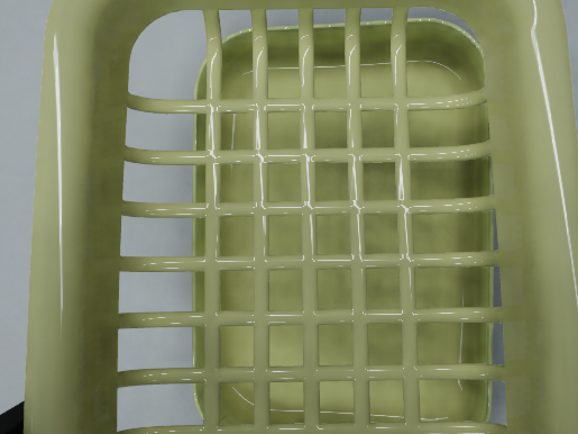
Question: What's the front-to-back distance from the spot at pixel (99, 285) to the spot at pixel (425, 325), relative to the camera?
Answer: About 3.1 inches

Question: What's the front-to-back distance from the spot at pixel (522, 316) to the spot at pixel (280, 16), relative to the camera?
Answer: About 3.7 inches

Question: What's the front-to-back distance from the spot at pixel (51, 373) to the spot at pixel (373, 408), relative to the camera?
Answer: About 3.5 inches

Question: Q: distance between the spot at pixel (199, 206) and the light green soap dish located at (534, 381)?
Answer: About 2.5 inches

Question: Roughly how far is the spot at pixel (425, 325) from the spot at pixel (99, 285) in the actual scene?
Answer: About 4.3 inches

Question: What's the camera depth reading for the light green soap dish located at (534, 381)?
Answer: About 3.6 inches

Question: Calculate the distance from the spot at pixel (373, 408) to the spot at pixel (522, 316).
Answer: About 3.8 inches

